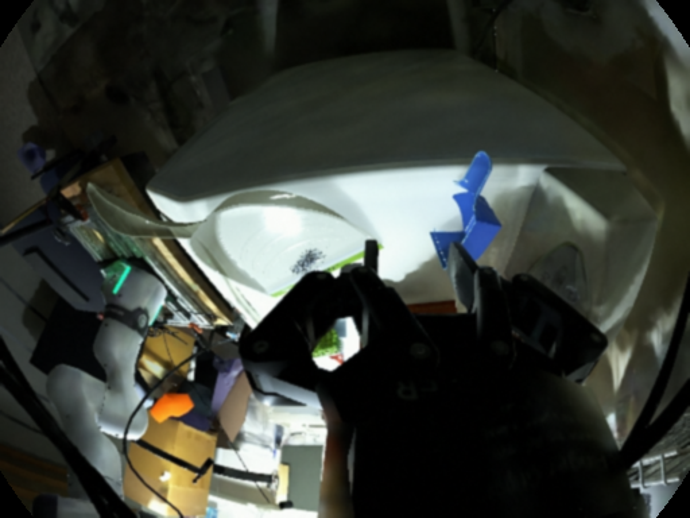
For this image, is the camera closer to the blue scoop at <479, 236> or not, when compared with the clear plastic dustpan at <240, 246>? Reply YES or NO. Answer: YES
For this image, is the camera closer to the surface at <341, 513> or not, when compared with the surface at <204, 119>? Reply YES or NO. Answer: YES
For this image, is the camera closer to the surface at <449, 359> or not, when compared with the surface at <152, 33>? Reply YES or NO. Answer: YES
For this image, is the camera closer to the surface at <542, 248> or not, when compared with the surface at <209, 60>? Reply YES or NO. Answer: YES
Compute the depth of the surface at <344, 292> in camera coordinates. Answer in inches. Answer: 4.8 in
Could you tell me how far apart the surface at <341, 513> and the clear plastic dustpan at <240, 246> really are? Answer in inches. Answer: 13.6 in
